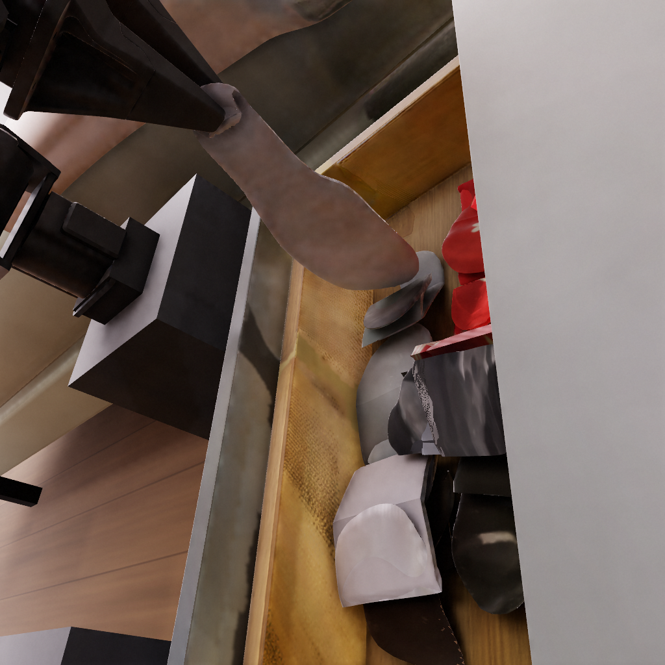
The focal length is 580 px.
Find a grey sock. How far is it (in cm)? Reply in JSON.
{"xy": [431, 271], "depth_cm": 37.7}
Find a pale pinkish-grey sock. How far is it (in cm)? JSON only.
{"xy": [361, 252], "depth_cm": 32.9}
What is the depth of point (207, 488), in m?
0.288
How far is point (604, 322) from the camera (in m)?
0.136
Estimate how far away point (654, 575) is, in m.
0.106
